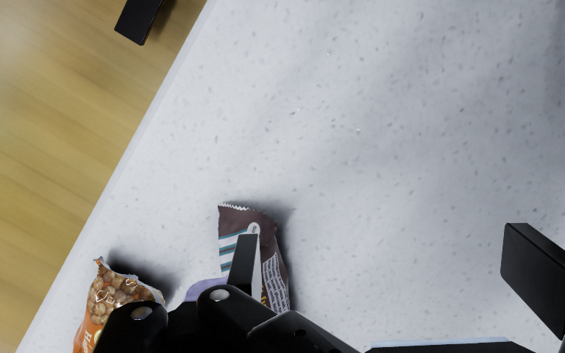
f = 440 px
### The spot at pixel (x=134, y=165) sits on which side of the fingers, left or right? Reply in plain English.
To center on the spot at pixel (x=134, y=165), the arm must translate left.

### how far in front of the tool tip is the spot at pixel (x=134, y=165), along the approach
[cm] Reply in plain English.
Counting only the direction the gripper points, the spot at pixel (x=134, y=165) is ahead of the jaw tips by 8.9 centimetres.

### Determine whether the spot at pixel (x=527, y=200) is positioned to the right of the gripper in the frame.
yes

### How far is the spot at pixel (x=486, y=223) beyond where the jaws currently end, along the gripper axis, in cm? Reply in plain English.
The axial distance from the jaws to the spot at pixel (x=486, y=223) is 8.5 centimetres.

### Can you confirm the spot at pixel (x=486, y=223) lies to the right of the end effector?
yes

### How far into the scene is the spot at pixel (x=527, y=200), counting from the camera, in cm? Reply in plain English.
The z-distance from the camera to the spot at pixel (x=527, y=200) is 25.5 centimetres.

